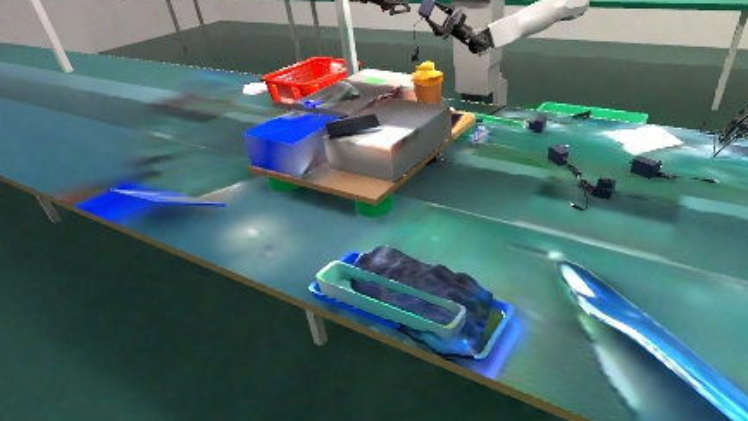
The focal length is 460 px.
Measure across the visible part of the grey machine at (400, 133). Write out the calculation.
Real size ≈ 36.0 cm
Edge pixels: (340, 170), (449, 105)
Size in pixels = √((449 − 340)² + (170 − 105)²) = 127 px
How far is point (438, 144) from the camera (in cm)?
130.0
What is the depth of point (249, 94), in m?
2.100
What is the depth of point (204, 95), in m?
2.136
